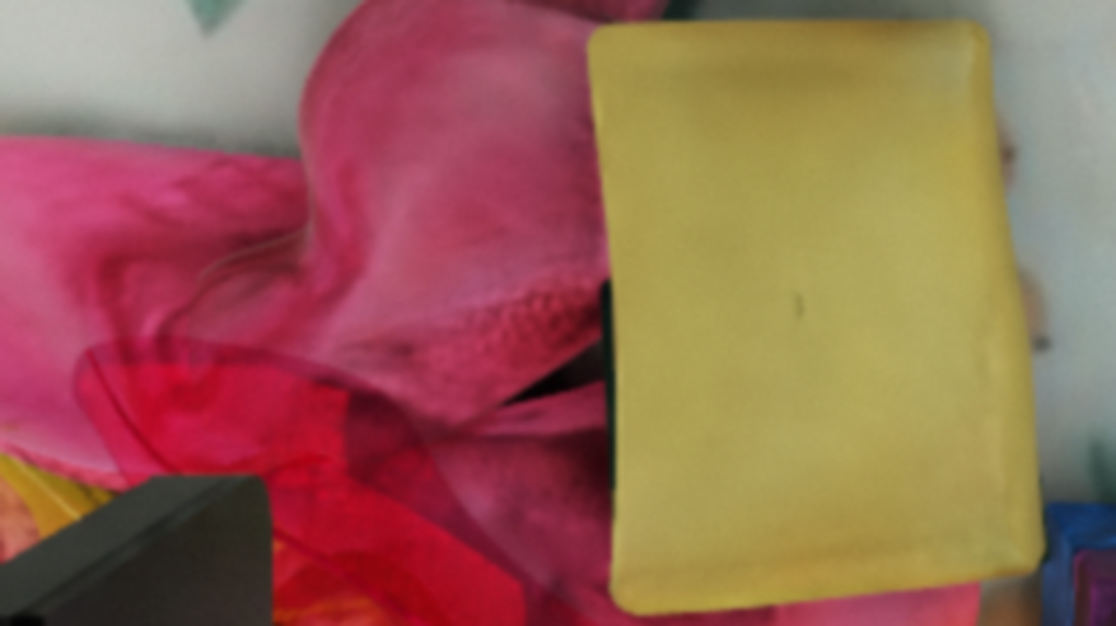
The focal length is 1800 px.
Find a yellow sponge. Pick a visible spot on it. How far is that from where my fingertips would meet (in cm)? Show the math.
Where the fingertips would meet: at (714, 625), depth: about 12.4 cm
Yellow sponge: at (827, 180), depth: about 30.4 cm
Ahead = object depth - fingertip depth = 30.4 - 12.4 = 18.0 cm
Right of the fingertips: about 1.1 cm
Down from the fingertips: about -2.1 cm
Total distance = sqrt(ahead^2 + right^2 + down^2) = sqrt(18.0^2 + 1.1^2 + (-2.1)^2) = 18.2 cm
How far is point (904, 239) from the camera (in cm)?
30.8
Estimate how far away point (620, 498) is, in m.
0.287
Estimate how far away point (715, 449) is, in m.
0.294
